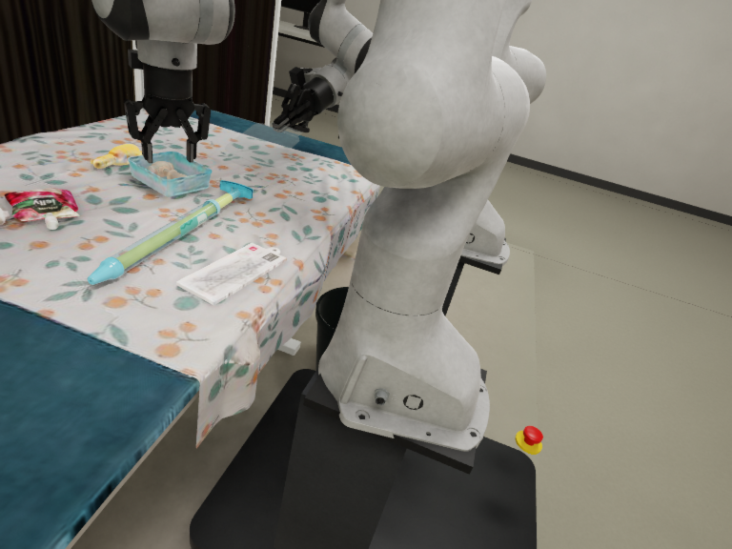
Identify the one closer to the camera: the red pouch at pixel (x=29, y=207) or the surface at (x=128, y=1).
The surface at (x=128, y=1)

Between the white package at pixel (x=209, y=285) and the surface at (x=424, y=51), which is nearer the lens?
The surface at (x=424, y=51)

From where this photo was taken, how far away is the yellow rubber chicken at pixel (x=118, y=158)? Roughly is fine. Write numbers in words.
Ninety-eight centimetres

From this vantage point, how far off is the blue green toy at pixel (x=137, y=254)? Roughly is fine. Write numbers in words.
Sixty-nine centimetres

Need depth of the surface at (x=269, y=494) from the camera. Roughly is fine. Write numbers in words.
One hundred one centimetres

From where this photo was taken, how far away is the surface at (x=363, y=528)? Roughly is fine. Write numbers in words.
Sixty-four centimetres

How far is the surface at (x=395, y=117) from where the picture was taken? Roughly is fine. Write numbers in words.
Thirty-two centimetres

Report the depth value at the surface at (x=8, y=458). Roughly is fine. Write numbers in words.
Forty-two centimetres

